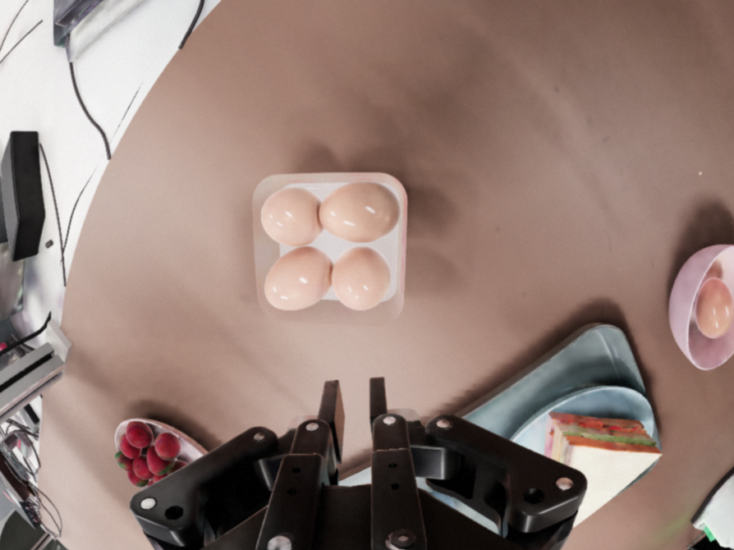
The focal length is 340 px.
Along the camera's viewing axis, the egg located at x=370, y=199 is 0.199 meters out.
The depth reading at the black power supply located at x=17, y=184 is 0.235 meters.
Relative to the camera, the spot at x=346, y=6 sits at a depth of 0.210 meters.
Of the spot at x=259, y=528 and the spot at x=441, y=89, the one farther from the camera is the spot at x=441, y=89.
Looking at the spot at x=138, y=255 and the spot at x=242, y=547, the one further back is the spot at x=138, y=255.
